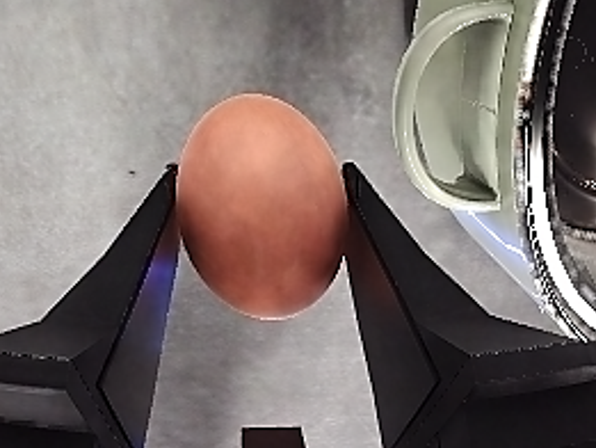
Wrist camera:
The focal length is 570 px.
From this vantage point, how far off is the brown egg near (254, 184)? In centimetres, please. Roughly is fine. 12
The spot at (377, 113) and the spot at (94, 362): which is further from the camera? spot at (377, 113)
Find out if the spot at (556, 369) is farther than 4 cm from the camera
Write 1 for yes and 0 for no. 1
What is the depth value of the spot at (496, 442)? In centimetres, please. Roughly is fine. 8
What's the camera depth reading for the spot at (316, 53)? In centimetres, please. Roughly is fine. 28
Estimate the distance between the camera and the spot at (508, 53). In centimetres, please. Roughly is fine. 17
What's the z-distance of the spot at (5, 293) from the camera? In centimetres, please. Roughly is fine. 33
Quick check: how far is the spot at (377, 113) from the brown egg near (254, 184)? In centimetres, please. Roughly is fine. 19
